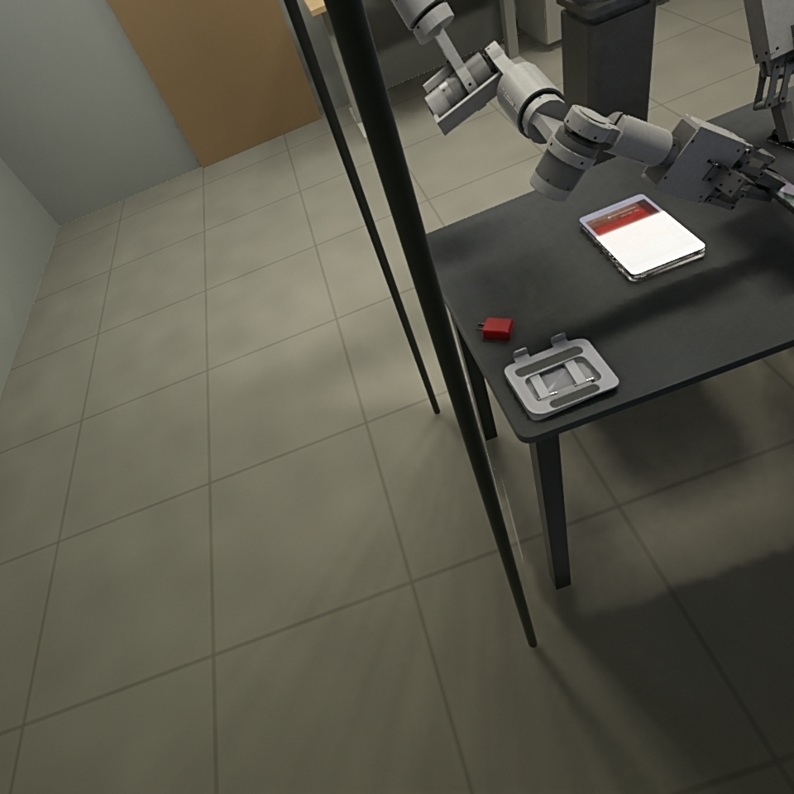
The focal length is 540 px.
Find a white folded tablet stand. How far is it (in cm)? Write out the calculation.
Position in the image: (538, 385)
Edges: (514, 391), (599, 354)
Apparent span = √((599 - 514)² + (391 - 354)²) = 93 px
Actual span ≈ 14.4 cm
Distance from the camera = focal length × actual span / apparent span = 540 × 14.4 / 93 = 83.6 cm
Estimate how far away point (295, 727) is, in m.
1.359
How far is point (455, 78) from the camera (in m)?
0.893
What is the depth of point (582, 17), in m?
1.072
